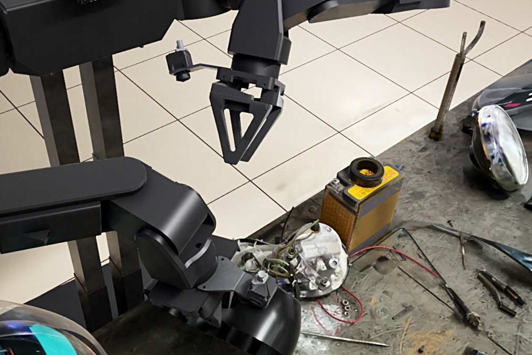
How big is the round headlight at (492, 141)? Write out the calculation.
Real size ≈ 16.2 cm
Endpoints: (481, 107), (509, 190)
Size in the image = sqrt((509 - 481)^2 + (190 - 107)^2) = 88 px
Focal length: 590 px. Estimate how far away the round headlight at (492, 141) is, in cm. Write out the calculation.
Distance from the camera = focal length * real size / size in the image = 590 * 16.2 / 88 = 108.6 cm
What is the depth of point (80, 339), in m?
1.71
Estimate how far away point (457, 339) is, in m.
0.87
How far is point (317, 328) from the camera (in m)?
0.87
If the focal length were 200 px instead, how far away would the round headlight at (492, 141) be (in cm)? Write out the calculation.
Distance from the camera = focal length * real size / size in the image = 200 * 16.2 / 88 = 36.8 cm
